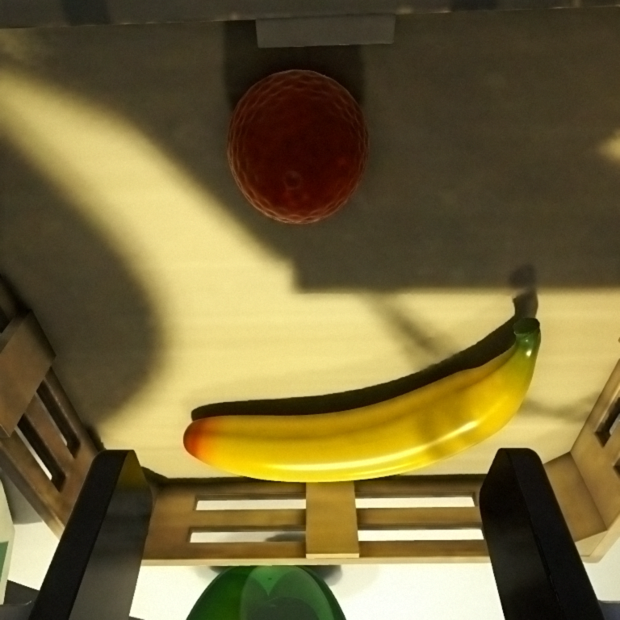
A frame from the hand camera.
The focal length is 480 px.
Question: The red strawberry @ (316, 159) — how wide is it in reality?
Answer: Around 43 mm across.

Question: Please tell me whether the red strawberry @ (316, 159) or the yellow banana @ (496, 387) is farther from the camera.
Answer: The more distant is the yellow banana.

